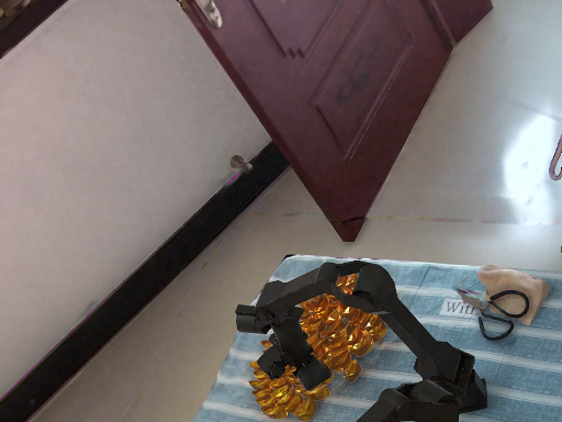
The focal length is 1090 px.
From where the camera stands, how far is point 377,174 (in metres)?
3.526

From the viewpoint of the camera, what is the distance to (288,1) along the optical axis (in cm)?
315.4

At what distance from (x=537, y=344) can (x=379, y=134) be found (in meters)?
1.405

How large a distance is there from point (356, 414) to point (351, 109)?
129.4 cm

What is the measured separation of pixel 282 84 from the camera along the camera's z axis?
314.7cm

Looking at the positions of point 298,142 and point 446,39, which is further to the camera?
point 446,39

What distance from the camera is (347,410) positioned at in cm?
237.0

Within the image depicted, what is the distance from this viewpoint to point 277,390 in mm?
2480

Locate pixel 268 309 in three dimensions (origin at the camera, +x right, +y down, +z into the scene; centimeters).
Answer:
(-2.5, 19.5, 216.3)

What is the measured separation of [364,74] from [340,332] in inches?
46.66

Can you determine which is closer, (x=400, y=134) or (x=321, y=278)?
(x=321, y=278)

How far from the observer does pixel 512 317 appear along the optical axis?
229.8cm

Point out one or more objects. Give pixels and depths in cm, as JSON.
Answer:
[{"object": "tan irregular block", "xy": [508, 277], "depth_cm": 234.1}, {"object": "glossy amber curved shell", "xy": [341, 366], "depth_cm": 244.1}, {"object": "black handled scissors", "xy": [476, 301], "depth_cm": 238.9}]

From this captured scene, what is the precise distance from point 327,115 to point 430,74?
609 mm

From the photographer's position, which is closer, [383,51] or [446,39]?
[383,51]

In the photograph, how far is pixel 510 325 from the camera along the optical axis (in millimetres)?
2284

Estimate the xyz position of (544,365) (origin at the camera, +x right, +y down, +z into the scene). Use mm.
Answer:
(531, 310, 2197)

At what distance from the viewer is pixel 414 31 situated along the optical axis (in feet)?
12.046
